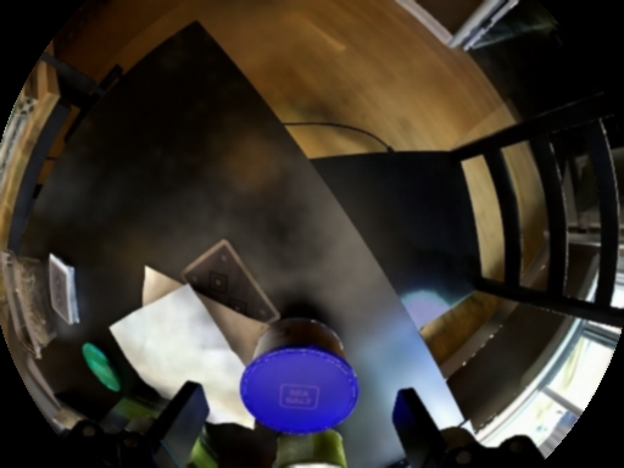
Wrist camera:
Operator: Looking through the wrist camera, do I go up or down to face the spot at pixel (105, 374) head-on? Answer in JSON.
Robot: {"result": "down"}
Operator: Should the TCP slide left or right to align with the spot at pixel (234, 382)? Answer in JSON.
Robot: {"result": "left"}
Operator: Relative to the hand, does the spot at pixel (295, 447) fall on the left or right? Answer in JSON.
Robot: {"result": "left"}
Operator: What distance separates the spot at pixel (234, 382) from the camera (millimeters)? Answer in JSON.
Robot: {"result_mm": 182}
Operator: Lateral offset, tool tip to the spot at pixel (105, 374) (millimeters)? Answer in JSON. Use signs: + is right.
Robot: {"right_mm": -305}
